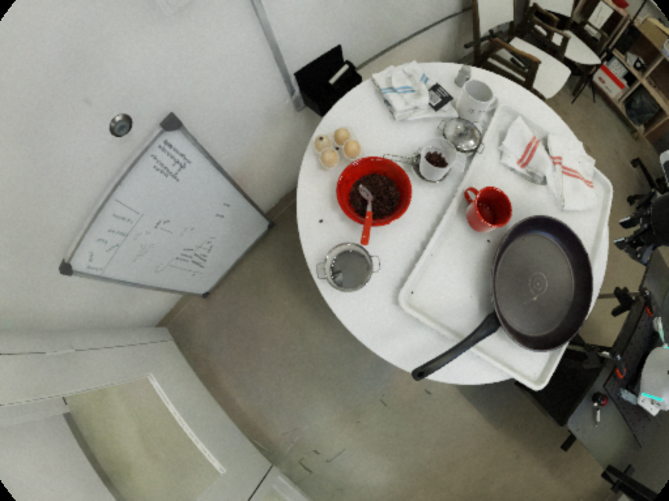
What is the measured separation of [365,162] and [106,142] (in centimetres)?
63.7

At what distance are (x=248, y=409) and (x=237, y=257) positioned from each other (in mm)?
823

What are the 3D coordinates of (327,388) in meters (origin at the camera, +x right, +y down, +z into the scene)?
(-0.035, 0.678, 1.263)

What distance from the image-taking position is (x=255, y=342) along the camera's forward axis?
4.422 feet

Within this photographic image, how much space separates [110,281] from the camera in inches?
29.25

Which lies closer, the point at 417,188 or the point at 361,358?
the point at 417,188

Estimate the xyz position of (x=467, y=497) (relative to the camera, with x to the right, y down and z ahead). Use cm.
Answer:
(75.9, 141.8, 102.4)

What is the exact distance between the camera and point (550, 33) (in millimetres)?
929

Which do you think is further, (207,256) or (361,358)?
(361,358)

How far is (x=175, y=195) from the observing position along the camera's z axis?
771mm

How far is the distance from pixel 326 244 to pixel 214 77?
0.530 metres

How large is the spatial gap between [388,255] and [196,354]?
4.303ft

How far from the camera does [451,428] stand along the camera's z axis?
1139 millimetres

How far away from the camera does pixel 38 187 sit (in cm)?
38.3

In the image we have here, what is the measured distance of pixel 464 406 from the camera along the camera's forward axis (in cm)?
115.4

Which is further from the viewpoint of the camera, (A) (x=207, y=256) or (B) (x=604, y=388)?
(A) (x=207, y=256)

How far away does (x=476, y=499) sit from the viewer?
1.011 metres
